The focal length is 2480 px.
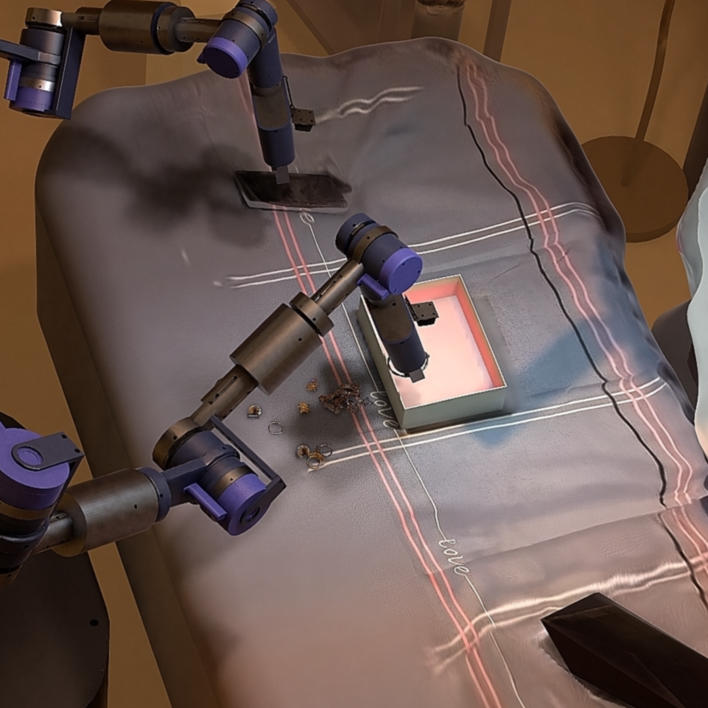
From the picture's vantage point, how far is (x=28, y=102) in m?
3.432

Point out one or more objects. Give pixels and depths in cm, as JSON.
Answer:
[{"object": "black phone", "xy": [308, 196], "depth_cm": 365.2}, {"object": "black small box", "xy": [619, 649], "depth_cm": 316.1}]

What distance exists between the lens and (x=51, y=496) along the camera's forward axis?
265.9 centimetres

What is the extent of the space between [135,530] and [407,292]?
773mm

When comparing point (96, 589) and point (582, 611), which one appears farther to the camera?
point (96, 589)

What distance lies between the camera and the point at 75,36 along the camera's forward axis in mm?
3435

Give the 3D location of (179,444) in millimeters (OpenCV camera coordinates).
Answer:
(-213, 111, 3035)

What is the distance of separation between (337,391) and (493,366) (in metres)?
0.221

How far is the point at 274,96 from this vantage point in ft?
11.121

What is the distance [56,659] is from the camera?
3.525 metres

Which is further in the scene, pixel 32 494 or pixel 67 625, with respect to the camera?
pixel 67 625

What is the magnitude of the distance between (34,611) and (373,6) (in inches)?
63.15

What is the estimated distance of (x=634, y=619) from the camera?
10.538 feet

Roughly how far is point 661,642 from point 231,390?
64.8 centimetres

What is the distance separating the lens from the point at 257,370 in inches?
119.86

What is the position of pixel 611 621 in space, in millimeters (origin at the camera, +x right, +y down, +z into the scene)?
(332, 345, 3201)

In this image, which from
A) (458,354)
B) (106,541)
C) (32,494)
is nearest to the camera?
(32,494)

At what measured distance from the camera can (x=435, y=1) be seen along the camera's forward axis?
13.061 feet
